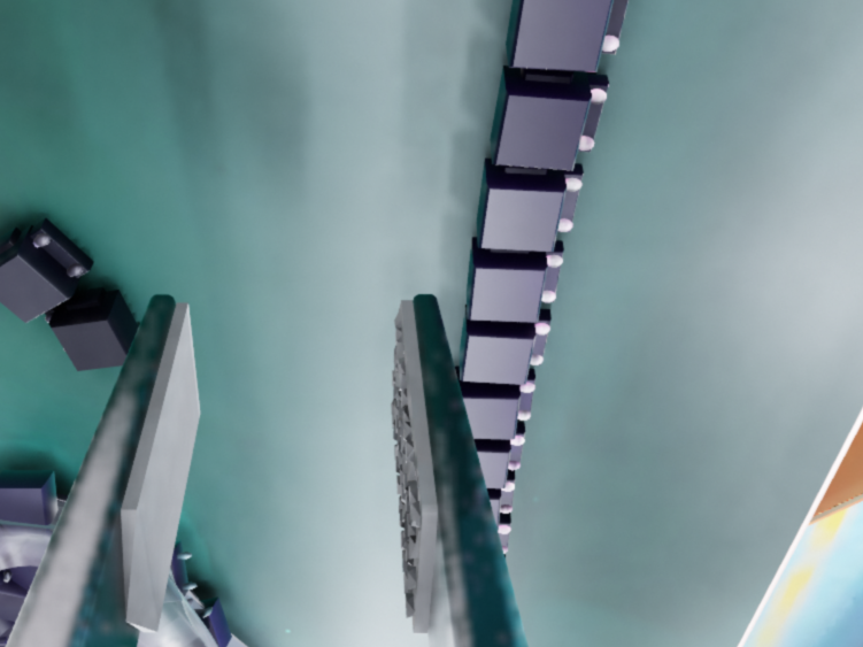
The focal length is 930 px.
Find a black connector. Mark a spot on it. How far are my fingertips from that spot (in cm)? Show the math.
Where the fingertips would meet: at (295, 357), depth ~ 16.4 cm
Black connector: at (557, 118), depth ~ 16.2 cm
Forward = object depth - fingertip depth = 16.2 - 16.4 = -0.2 cm
Right of the fingertips ~ 4.6 cm
Down from the fingertips ~ -4.2 cm
Straight-line distance = sqrt(forward**2 + right**2 + down**2) = sqrt((-0.2)**2 + 4.6**2 + (-4.2)**2) = 6.2 cm
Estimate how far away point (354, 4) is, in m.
0.162
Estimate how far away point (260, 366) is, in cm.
22.5
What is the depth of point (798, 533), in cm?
25.4
